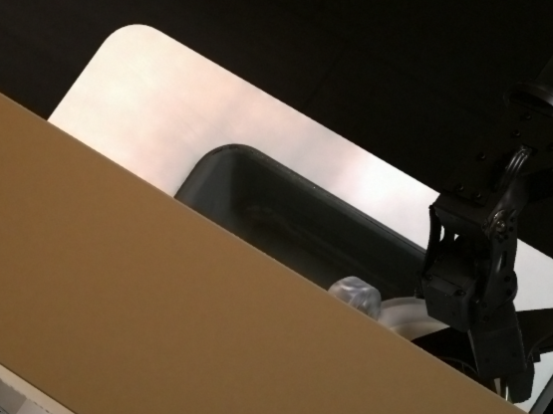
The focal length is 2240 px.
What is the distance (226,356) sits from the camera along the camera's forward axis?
44.94 inches

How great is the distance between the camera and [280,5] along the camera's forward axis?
2247mm

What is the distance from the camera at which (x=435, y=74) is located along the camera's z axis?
7.221ft

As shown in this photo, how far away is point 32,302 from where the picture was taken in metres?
1.165

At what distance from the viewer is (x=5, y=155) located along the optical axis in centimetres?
119.3

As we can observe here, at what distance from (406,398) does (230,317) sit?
0.099 m

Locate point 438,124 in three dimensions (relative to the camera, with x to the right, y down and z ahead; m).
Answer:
(0.157, -0.080, 2.184)

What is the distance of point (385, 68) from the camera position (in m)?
2.210

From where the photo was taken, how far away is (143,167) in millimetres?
1613

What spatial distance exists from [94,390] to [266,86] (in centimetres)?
110.1

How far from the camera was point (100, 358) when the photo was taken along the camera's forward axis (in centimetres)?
115.0

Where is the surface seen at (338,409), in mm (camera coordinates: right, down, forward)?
(31, 101, 1125)

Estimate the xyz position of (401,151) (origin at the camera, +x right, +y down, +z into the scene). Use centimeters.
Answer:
(12.1, -5.4, 218.1)

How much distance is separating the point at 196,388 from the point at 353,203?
46.4cm

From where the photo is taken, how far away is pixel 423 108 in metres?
2.191

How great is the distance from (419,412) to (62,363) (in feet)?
0.609
